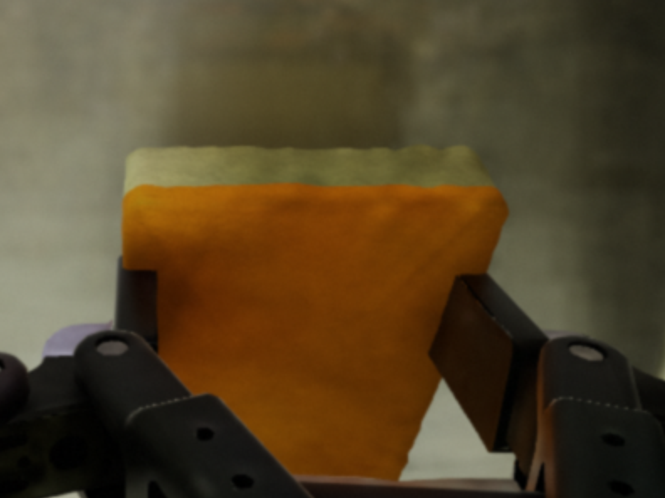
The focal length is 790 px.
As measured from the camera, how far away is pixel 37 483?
10.9 cm

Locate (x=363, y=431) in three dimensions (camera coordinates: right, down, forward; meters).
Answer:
(0.005, 0.043, 0.193)

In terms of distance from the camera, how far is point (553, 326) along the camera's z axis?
0.763 feet

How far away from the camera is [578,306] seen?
230 millimetres

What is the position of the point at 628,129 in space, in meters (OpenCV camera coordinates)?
(0.064, -0.027, 0.207)

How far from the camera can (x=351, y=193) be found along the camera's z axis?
0.484 feet

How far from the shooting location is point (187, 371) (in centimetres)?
17.0

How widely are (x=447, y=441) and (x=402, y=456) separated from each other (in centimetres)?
4.9

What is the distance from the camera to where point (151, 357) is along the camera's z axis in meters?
0.112

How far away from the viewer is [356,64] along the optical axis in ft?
0.617

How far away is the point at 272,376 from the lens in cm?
17.5

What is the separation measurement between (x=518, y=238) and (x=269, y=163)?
88 millimetres

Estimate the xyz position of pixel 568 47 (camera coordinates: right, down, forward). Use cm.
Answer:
(4.8, -4.4, 19.5)

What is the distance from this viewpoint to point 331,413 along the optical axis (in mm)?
187
